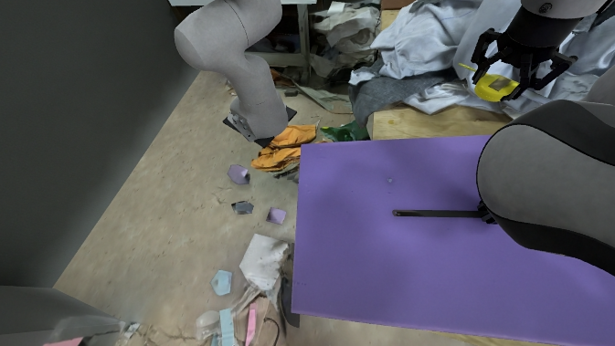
**depth of the dark grey fabric at [408, 85]
In cm, please.**
70.4

**The whitish flat scrap at [262, 266] less wide than 10 centimetres? Yes or no?**
no

**Ranking the pink scrap at [249, 323] and the yellow tape measure at [503, 89] by distance from the camera, which comes out farther?**
pink scrap

**Which of these is closer to the viewer: the thin metal blade or the whitish flat scrap at [262, 266]?**
thin metal blade

